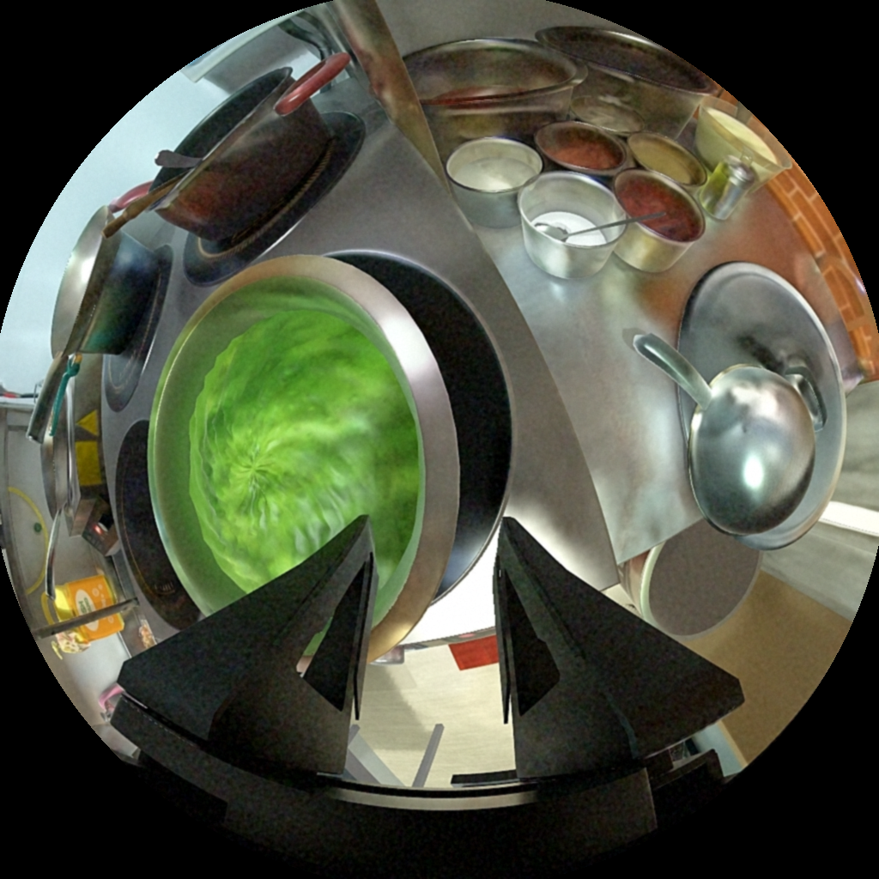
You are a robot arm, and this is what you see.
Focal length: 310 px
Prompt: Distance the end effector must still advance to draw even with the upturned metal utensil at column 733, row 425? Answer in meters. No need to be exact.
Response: about 0.12m

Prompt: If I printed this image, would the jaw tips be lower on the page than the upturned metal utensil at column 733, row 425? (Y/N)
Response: Y

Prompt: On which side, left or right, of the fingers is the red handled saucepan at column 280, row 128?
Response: left

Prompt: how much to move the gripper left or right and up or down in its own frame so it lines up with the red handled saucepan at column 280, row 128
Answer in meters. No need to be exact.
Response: left by 0.14m, up by 0.24m

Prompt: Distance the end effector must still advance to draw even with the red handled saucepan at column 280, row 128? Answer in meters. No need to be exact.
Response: about 0.19m

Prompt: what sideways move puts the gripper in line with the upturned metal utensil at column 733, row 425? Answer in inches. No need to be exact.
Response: right by 11in

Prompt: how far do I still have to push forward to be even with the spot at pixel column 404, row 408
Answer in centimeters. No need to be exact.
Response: about 5cm

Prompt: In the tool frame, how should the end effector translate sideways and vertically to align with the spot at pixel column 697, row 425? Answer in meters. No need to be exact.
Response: right by 0.28m, down by 0.04m

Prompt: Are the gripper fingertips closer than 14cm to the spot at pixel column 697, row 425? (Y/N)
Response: N

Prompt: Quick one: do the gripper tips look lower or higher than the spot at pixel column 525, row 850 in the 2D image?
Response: higher

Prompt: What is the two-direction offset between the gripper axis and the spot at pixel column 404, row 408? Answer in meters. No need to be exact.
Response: left by 0.01m, up by 0.02m

